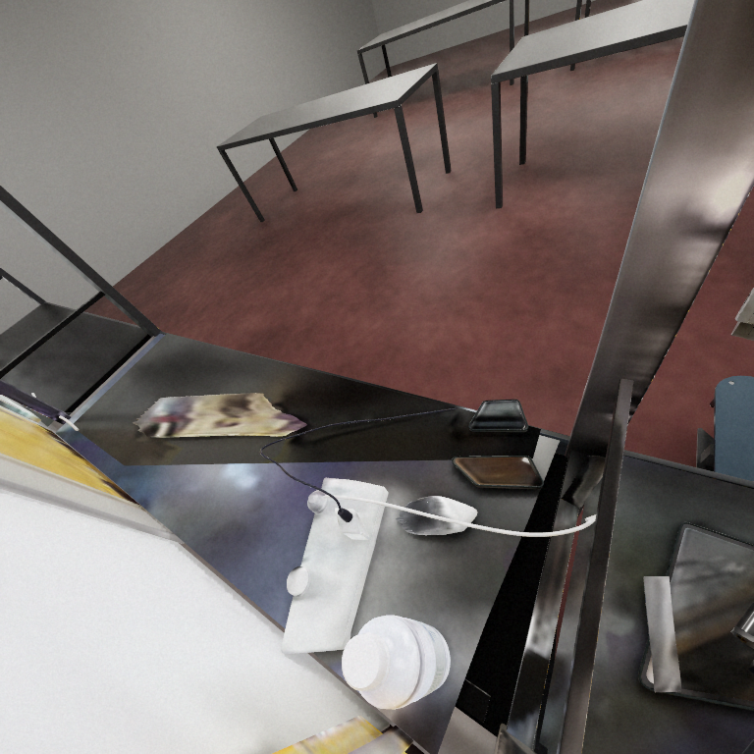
1. Depth to the flat brown panel at (497, 469), please. Use cm. Round it.
The z-distance from the camera to the flat brown panel at (497, 469) is 51 centimetres.
2. What's the minimum gripper opening that fits around the flat brown panel at (497, 469)? Use cm. Round it.
The estimated width of the flat brown panel at (497, 469) is 5 centimetres.
3. Estimate the actual length of the flat brown panel at (497, 469). Use cm. Round it.
Based on the photo, the length of the flat brown panel at (497, 469) is estimated at 12 centimetres.
